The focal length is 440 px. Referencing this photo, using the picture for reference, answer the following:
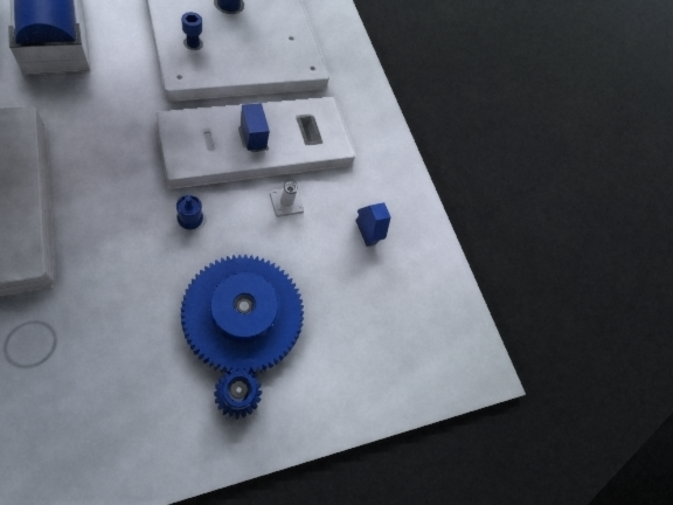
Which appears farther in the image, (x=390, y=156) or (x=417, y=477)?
(x=390, y=156)

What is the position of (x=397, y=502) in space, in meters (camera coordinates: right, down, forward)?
(0.029, 0.122, 0.219)

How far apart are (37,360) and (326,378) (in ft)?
0.458

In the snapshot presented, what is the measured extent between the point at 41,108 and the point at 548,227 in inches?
13.21

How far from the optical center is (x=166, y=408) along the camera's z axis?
0.202 metres

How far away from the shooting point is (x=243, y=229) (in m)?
0.251

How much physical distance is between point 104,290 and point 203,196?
0.076 metres

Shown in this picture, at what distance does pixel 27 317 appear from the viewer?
0.202m

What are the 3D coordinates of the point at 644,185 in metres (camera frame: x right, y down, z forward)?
(0.232, -0.051, 0.359)

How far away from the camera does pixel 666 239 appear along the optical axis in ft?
1.114

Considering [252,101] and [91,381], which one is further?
[252,101]

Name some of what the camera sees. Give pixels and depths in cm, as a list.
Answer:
- small blue cylinder (185, 208): 23.2 cm
- large blue gear (217, 313): 20.7 cm
- small blue fastener (188, 27): 27.0 cm
- small blue gear (226, 400): 19.2 cm

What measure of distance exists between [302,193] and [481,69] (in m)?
0.205

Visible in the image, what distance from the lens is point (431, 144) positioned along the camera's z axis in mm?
324

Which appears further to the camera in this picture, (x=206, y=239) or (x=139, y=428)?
(x=206, y=239)

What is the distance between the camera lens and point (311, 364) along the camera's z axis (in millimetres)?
229

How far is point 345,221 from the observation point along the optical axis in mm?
270

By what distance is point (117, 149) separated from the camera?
251 millimetres
